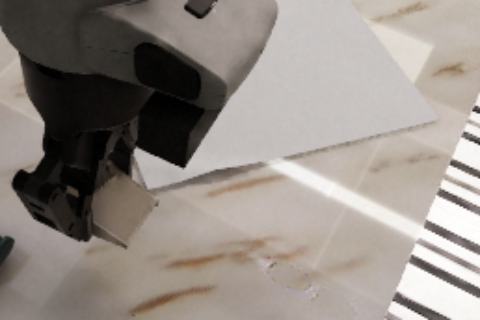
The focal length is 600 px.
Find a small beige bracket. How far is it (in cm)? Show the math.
Location: (118, 196)
Edge pixels: (96, 235), (134, 180)
Span in pixels = √((134 - 96)² + (235 - 180)²) = 67 px
True span ≈ 5.0 cm
Distance = focal length × true span / span in pixels = 600 × 5.0 / 67 = 44.8 cm
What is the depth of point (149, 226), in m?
0.498
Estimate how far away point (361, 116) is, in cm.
57.3
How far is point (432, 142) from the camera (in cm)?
56.2
